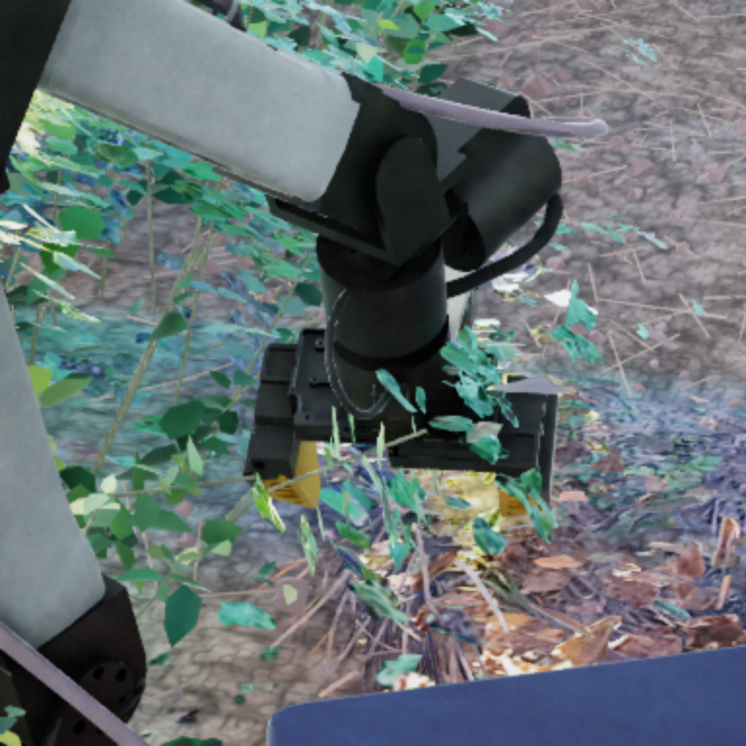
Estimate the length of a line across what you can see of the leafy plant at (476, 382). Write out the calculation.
True size ~ 2.0 cm
Edges: (458, 392), (497, 373)
Apparent size = sqrt((497 - 458)**2 + (392 - 373)**2) = 43 px
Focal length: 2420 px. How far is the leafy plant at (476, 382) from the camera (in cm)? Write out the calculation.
Depth = focal length * true size / apparent size = 2420 * 2.0 / 43 = 112.6 cm
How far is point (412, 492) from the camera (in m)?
1.165
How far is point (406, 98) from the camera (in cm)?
102.7
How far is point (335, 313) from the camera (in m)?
1.061
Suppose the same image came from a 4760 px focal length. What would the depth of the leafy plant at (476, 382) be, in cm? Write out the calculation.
Depth = focal length * true size / apparent size = 4760 * 2.0 / 43 = 221.4 cm
